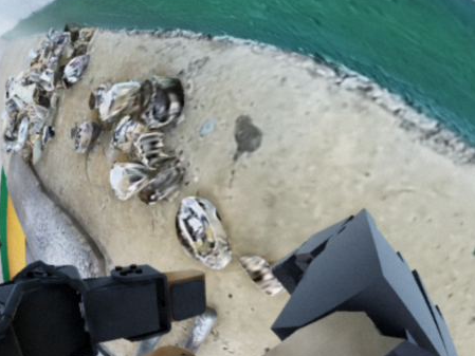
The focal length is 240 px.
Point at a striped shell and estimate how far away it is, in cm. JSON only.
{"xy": [266, 276], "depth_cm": 17.7}
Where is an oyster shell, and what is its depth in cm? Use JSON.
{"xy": [158, 187], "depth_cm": 21.9}
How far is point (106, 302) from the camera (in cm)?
8.3
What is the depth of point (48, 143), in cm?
33.1
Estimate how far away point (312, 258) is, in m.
0.080
